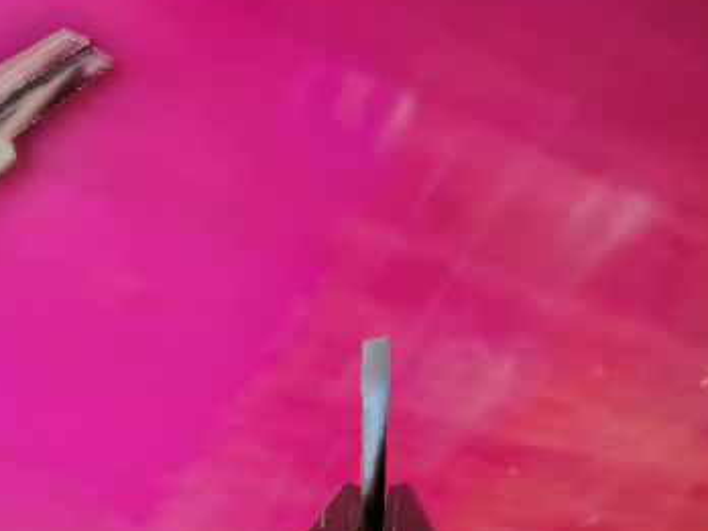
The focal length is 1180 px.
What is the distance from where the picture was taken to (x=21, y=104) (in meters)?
0.19

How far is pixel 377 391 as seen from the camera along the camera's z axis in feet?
0.43

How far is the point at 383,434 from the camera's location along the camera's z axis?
13.6 cm

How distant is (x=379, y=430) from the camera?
135 millimetres
